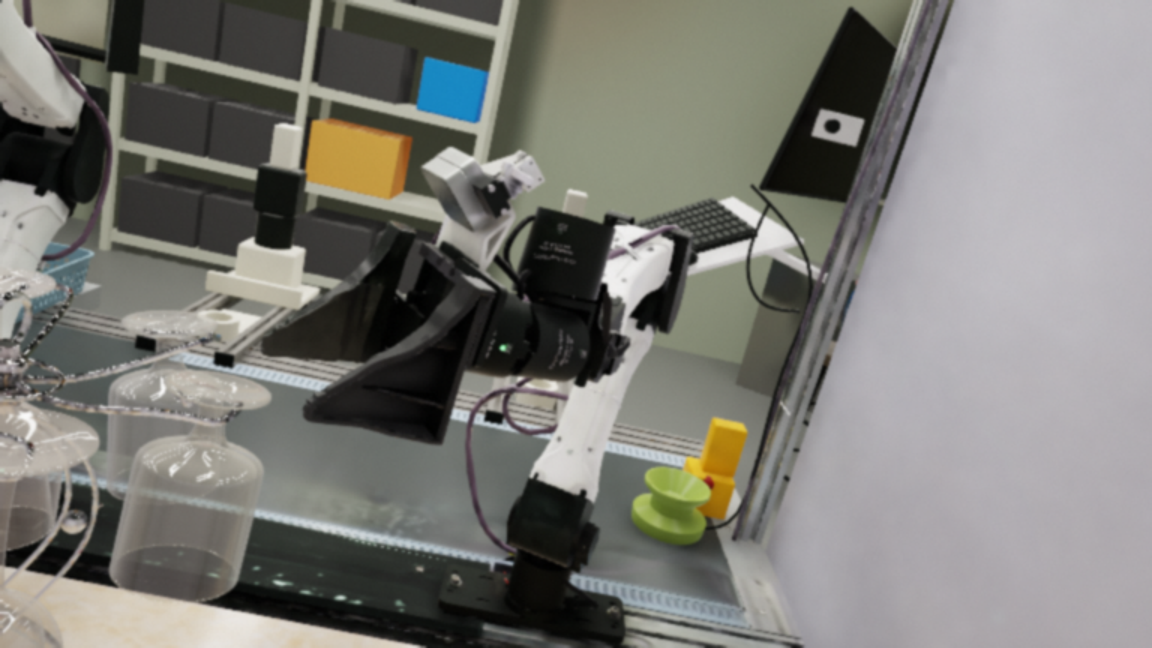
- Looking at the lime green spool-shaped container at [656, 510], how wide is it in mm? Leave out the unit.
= 93
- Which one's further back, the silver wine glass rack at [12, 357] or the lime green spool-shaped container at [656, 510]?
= lime green spool-shaped container
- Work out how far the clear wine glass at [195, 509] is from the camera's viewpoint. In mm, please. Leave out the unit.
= 431
